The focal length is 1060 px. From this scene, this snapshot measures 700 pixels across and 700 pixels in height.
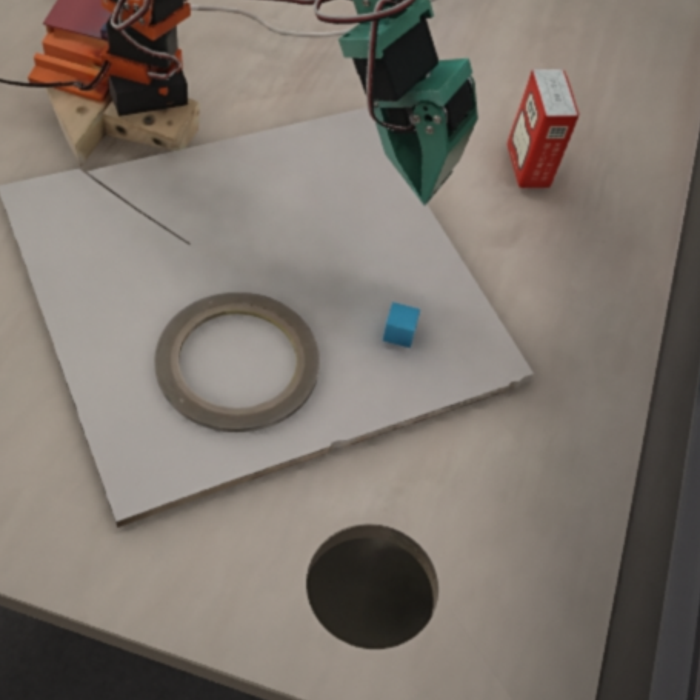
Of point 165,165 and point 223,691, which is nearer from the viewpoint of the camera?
point 165,165

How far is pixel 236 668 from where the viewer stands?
0.59m

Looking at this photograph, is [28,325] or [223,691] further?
[223,691]

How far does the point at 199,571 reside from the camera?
0.62 m

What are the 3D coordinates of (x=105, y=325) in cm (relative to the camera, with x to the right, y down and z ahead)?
(-16.2, -1.6, 70.5)

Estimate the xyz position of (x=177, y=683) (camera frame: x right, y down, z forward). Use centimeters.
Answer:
(-21.2, 41.1, 130.7)

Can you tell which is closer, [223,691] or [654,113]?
[654,113]

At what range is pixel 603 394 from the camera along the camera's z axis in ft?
2.38

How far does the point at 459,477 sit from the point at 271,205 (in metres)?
0.25

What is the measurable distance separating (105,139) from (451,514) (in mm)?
397

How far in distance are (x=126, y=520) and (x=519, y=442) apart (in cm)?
25.6

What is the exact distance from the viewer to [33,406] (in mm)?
675

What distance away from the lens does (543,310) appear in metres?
0.76

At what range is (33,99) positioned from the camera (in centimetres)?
83.3

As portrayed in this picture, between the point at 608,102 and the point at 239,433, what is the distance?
0.46m

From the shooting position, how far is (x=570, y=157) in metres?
0.86

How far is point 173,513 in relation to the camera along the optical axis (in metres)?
0.64
